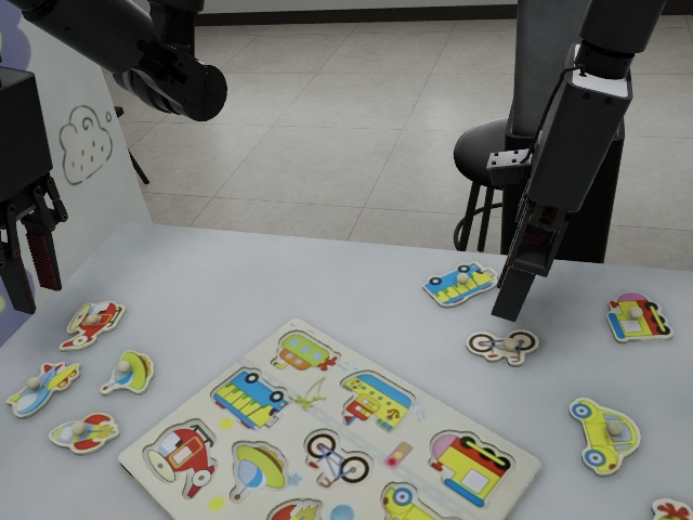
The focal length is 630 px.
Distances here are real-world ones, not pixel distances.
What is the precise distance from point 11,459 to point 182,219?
176.6 centimetres

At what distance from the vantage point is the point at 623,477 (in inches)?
19.87

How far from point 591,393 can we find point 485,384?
95mm

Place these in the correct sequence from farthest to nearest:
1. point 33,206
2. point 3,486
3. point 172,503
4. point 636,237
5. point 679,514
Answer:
point 636,237 → point 33,206 → point 3,486 → point 172,503 → point 679,514

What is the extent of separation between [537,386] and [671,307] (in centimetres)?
18.1

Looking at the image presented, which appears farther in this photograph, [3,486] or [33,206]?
[33,206]

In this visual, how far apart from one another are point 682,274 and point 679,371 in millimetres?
145

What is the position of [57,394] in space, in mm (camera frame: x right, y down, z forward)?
(-299, 140, 651)

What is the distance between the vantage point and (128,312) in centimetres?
74.4

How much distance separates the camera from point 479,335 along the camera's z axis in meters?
0.640

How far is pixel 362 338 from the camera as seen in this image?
663 millimetres

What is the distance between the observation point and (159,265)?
2.660ft

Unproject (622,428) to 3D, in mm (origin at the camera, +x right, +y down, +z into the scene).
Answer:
(230, 140, 524)

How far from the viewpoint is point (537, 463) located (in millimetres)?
516

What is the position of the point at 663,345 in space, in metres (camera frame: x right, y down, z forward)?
(0.306, 0.082, 0.608)

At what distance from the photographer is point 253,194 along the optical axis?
2.382 metres

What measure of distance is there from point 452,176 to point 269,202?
0.682 metres

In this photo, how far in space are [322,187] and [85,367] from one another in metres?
1.736

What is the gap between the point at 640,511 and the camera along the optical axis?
481 millimetres

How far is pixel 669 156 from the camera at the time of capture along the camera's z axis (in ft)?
7.367

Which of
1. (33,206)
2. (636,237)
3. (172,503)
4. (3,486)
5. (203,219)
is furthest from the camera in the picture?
(203,219)

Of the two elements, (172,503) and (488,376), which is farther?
(488,376)
